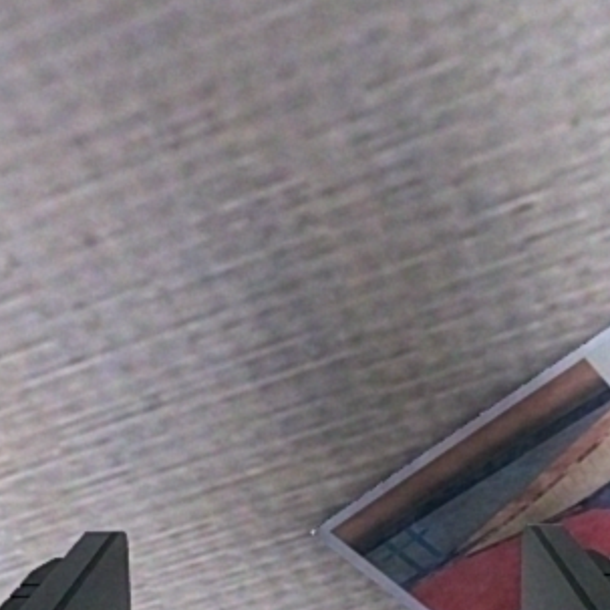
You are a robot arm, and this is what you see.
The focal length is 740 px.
Pixel x=41, y=278 or the postcard seen at x=445, y=530: which one is nearer the camera?
=> Pixel x=41, y=278
What distance separates pixel x=470, y=260 from the camera in millimetres?
=> Roughly 211 millimetres
How far does the camera sit from pixel x=264, y=357 in millimetres?
=> Roughly 228 millimetres
